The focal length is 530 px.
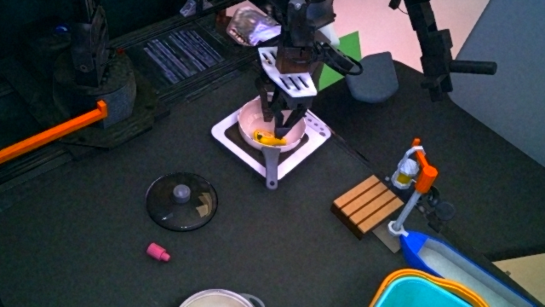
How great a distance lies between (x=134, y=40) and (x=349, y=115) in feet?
1.89

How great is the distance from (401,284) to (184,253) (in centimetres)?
31.9

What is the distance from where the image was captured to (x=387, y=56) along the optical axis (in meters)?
1.47

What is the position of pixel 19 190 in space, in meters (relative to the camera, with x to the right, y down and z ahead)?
(-0.390, 0.057, 0.816)

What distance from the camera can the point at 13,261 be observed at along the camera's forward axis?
2.431ft

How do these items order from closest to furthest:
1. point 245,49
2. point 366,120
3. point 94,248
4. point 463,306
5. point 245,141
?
point 463,306, point 94,248, point 245,141, point 245,49, point 366,120

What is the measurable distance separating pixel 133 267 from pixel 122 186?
146 mm

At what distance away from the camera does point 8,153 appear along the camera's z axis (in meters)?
0.49

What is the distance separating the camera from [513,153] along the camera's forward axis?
137.6 centimetres

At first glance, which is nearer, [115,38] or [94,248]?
[94,248]

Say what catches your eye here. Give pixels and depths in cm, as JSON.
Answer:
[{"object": "slatted wooden block", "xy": [371, 202], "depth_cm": 87.9}, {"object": "lantern", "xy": [398, 180], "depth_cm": 81.5}, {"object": "bung", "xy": [156, 254], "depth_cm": 76.7}]

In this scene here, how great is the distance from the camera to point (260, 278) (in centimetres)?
78.6

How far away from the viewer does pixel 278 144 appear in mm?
914

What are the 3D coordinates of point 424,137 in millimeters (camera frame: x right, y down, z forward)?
(390, -40, 1358)

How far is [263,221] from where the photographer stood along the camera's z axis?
85.2cm

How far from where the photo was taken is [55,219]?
0.79 m

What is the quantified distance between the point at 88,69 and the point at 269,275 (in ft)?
1.35

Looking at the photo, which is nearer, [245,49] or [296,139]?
[296,139]
